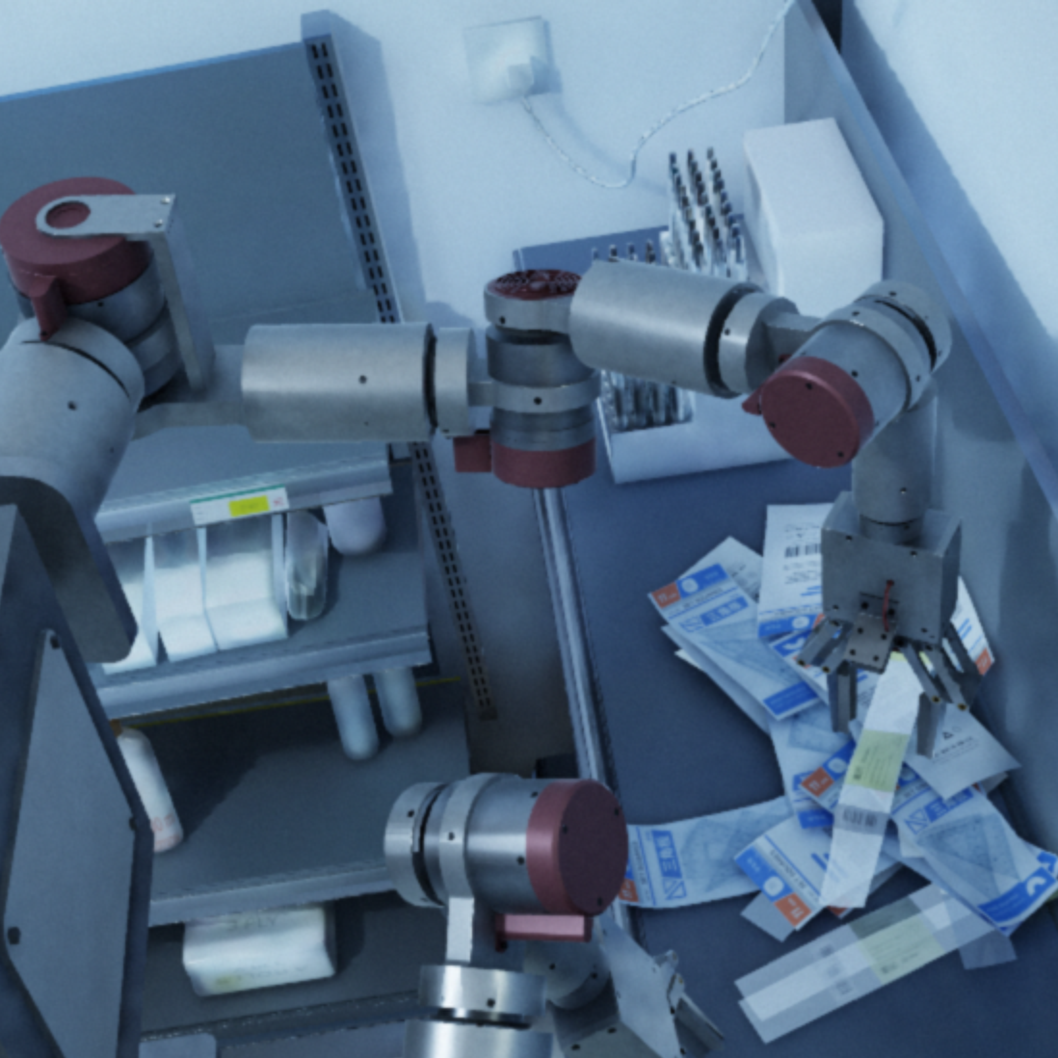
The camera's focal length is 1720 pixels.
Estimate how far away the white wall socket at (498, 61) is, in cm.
184.7
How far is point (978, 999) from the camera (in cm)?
119.6
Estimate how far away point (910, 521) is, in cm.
109.2
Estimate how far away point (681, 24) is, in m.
1.841
